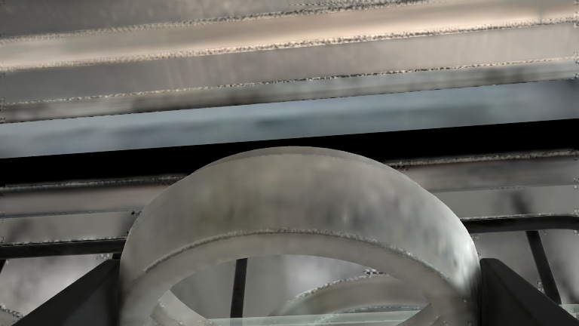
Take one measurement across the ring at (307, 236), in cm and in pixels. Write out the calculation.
Physical size ≈ 5.5 cm
Opposite edges: (128, 236), (470, 236)
Size in the image = 470 − 128 = 342 px
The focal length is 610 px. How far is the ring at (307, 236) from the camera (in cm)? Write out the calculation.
Distance from the camera = focal length × physical size ÷ size in the image = 610 × 5.5 ÷ 342 = 9.8 cm
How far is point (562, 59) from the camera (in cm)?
17.2
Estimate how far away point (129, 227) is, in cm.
23.0
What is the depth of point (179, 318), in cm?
12.8
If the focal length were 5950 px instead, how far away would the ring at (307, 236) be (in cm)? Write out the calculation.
Distance from the camera = focal length × physical size ÷ size in the image = 5950 × 5.5 ÷ 342 = 95.7 cm
